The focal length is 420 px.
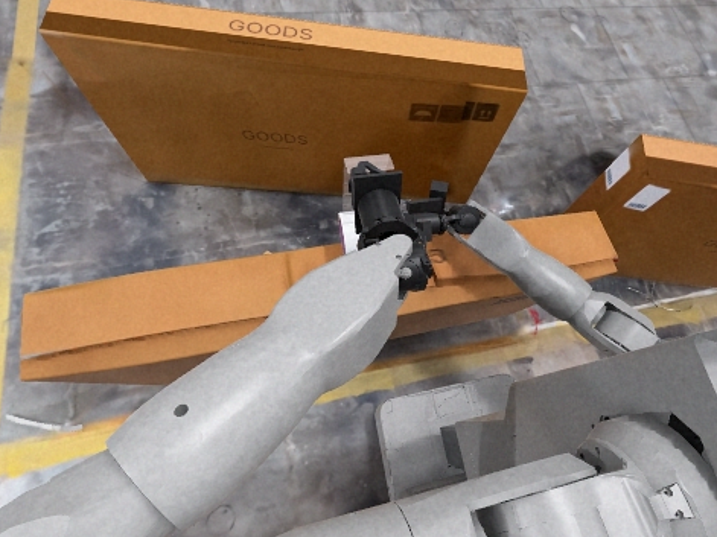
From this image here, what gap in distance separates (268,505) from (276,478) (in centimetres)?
8.6

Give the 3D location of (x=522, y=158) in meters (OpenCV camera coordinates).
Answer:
(0.860, -0.563, 2.057)

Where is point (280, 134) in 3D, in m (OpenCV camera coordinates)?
(-0.260, -0.482, 1.556)

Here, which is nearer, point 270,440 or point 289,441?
point 270,440

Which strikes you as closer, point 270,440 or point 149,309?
point 270,440

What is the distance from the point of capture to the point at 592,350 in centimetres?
171.6

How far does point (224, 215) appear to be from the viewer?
188.4 centimetres

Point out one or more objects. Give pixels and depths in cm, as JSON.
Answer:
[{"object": "orange cardboard box", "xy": [302, 111], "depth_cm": 143.8}]

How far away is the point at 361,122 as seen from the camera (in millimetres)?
1462

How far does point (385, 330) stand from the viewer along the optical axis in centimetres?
46.7

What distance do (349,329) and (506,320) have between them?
59.67 inches

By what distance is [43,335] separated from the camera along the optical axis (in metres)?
0.937

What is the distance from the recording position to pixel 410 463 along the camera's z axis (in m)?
1.330

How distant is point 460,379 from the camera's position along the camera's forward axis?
1661 millimetres

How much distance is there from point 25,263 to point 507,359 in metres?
1.928

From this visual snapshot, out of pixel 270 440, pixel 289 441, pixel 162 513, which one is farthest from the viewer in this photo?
pixel 289 441

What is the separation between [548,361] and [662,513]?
1.512 meters

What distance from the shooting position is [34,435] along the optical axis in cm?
156.8
